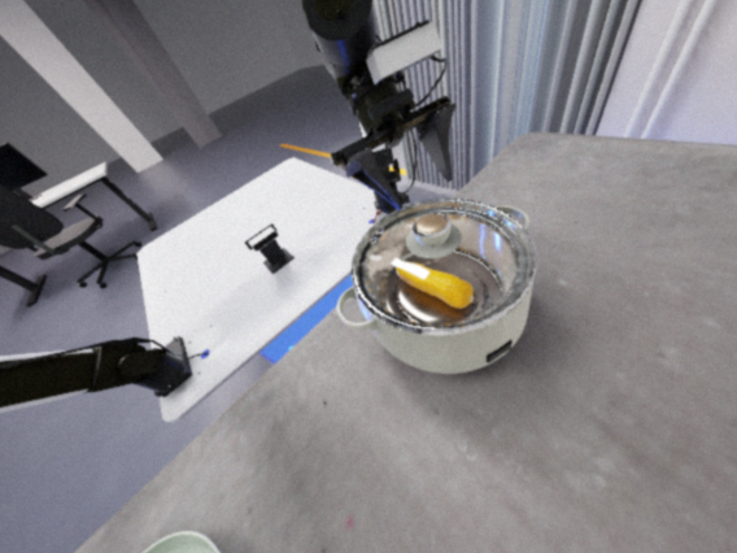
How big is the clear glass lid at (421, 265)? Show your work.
Actual size ≈ 22.7 cm
Endpoints: (351, 265), (537, 265)
Size in pixels = 537 - 351 = 186 px
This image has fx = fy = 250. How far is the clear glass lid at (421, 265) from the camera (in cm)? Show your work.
Distance from the camera = focal length × actual size / size in pixels = 250 × 22.7 / 186 = 30.5 cm
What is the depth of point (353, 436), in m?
0.344
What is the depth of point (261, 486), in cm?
33.6
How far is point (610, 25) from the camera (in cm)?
85.1
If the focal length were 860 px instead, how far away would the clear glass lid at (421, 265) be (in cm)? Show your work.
Distance from the camera = focal length × actual size / size in pixels = 860 × 22.7 / 186 = 105.0 cm
